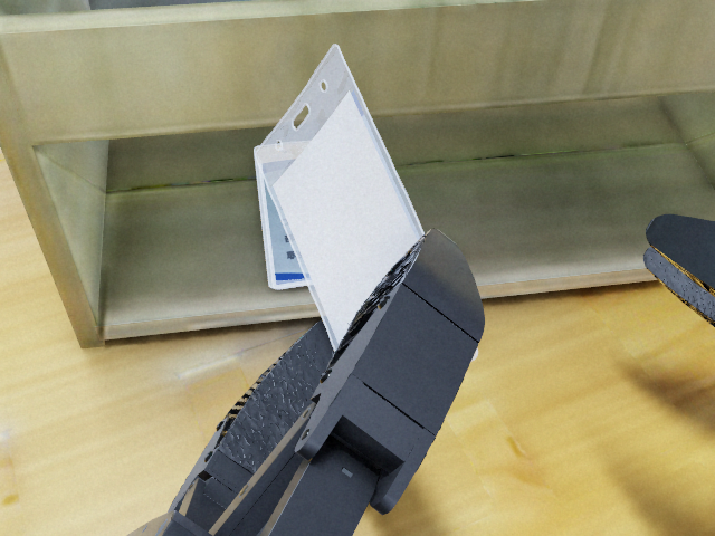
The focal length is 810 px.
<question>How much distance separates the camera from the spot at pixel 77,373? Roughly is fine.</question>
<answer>roughly 43 cm</answer>
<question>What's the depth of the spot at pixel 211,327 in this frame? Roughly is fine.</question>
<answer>roughly 45 cm</answer>
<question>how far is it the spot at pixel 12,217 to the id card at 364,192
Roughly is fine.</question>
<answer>roughly 31 cm</answer>
